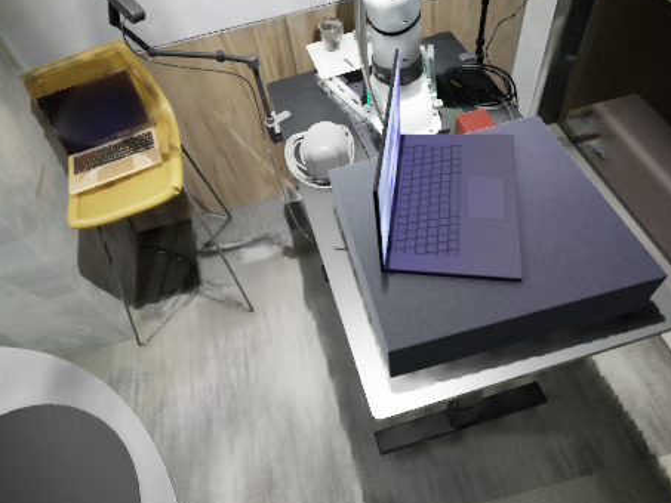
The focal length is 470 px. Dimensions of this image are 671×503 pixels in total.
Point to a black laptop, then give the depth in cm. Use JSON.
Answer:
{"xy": [445, 207], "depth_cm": 91.0}

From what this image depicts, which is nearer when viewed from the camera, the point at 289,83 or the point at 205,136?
the point at 289,83

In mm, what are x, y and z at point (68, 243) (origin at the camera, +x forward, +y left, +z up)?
(1667, 955, 29)

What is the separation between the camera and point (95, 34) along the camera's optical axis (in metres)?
1.56

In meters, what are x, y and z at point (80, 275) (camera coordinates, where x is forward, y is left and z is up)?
(1.696, 0.926, -0.089)

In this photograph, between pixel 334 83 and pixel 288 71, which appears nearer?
pixel 334 83

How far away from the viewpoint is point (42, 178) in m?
1.59

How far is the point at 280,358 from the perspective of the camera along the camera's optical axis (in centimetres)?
188.6

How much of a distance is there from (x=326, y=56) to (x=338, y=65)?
0.07 meters

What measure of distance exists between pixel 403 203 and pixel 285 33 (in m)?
1.10

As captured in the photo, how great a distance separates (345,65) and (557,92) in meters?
1.41

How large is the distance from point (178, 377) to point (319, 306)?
0.63 meters

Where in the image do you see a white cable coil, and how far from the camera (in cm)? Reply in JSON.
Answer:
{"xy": [289, 150], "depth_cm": 123.7}

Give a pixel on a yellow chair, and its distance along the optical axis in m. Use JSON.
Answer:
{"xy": [70, 70], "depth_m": 1.510}

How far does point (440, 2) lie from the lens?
175.6cm

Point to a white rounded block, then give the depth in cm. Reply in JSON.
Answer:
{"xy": [326, 154], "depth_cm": 107.4}

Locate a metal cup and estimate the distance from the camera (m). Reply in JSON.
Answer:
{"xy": [329, 36], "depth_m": 1.353}

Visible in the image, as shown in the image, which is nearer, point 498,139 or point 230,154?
point 498,139

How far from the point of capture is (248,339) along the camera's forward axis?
6.396ft

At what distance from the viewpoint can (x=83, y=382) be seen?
75.8 centimetres

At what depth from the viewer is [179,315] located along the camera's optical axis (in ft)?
6.73

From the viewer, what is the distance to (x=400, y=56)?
105.3 centimetres
